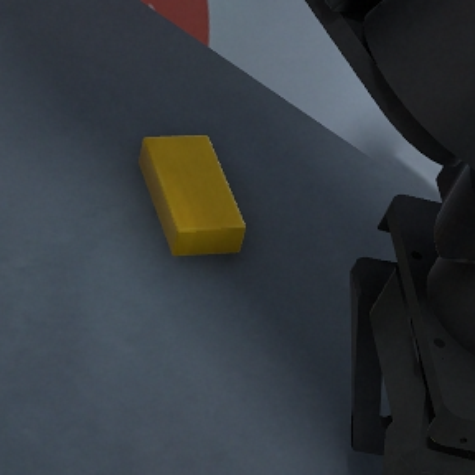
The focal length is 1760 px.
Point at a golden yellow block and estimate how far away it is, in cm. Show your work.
Location: (178, 169)
Edge pixels: (155, 208), (227, 181)
Apparent span = sqrt((227 - 155)^2 + (208 - 181)^2) = 77 px
Real span ≈ 3.3 cm
Distance = focal length * real span / apparent span = 1760 * 3.3 / 77 = 75.4 cm
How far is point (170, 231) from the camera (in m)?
0.737
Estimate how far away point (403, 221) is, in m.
0.589
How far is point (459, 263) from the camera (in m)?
0.547
